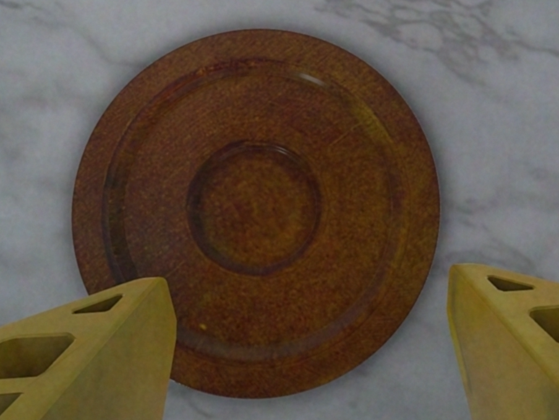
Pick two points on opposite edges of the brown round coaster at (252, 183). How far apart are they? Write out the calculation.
Real size ≈ 10.9 cm
Opposite edges: (132, 78), (387, 341)
Apparent size = √((387 − 132)² + (341 − 78)²) = 366 px
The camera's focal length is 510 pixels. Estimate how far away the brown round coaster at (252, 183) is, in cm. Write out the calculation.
Distance = focal length × real size / apparent size = 510 × 10.9 / 366 = 15.2 cm
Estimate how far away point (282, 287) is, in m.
0.153
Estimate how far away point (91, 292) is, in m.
0.150
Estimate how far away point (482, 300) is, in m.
0.076
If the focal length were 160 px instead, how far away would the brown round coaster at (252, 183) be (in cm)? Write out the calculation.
Distance = focal length × real size / apparent size = 160 × 10.9 / 366 = 4.8 cm
